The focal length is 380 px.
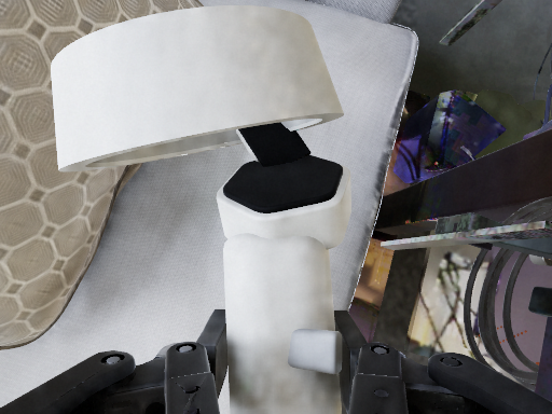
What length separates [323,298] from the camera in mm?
125

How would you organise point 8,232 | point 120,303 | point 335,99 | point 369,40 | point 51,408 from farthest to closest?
point 369,40 → point 120,303 → point 8,232 → point 335,99 → point 51,408

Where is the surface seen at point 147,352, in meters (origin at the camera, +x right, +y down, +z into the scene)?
(-0.169, 0.190, 0.494)

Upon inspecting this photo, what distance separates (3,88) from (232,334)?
0.314 meters

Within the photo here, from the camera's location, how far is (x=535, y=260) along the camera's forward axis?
0.293 metres

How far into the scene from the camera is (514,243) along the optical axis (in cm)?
27.8

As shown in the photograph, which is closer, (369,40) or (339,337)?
(339,337)

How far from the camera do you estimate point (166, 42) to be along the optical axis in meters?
0.084

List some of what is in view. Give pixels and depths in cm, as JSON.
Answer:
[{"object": "white vr controller", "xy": [299, 202], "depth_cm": 12.2}]

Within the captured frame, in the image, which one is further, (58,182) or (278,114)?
(58,182)

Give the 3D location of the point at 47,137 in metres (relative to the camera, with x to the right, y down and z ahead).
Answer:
(-0.209, -0.064, 0.345)

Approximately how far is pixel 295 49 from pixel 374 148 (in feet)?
1.599

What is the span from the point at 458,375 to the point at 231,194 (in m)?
0.086

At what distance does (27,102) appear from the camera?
325 millimetres

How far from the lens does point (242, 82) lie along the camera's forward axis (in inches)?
3.42

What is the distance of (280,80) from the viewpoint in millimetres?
92

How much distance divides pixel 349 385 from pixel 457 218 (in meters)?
0.222

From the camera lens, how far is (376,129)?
563 millimetres
